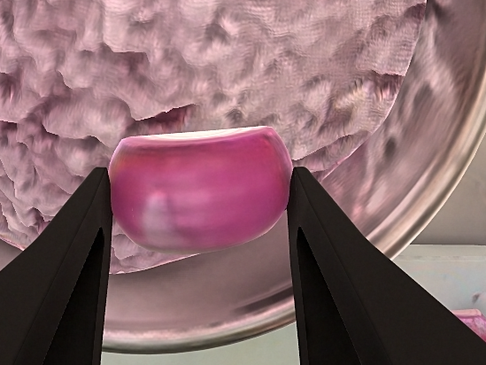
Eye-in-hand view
Determine whether the onion @ (203, 174) is wider than 1cm.
(1) Yes (2) No
(1)
How far does the onion @ (203, 174) extend at its longest?
(1) 4.5cm (2) 21.8cm (3) 7.6cm (4) 12.9cm
(1)
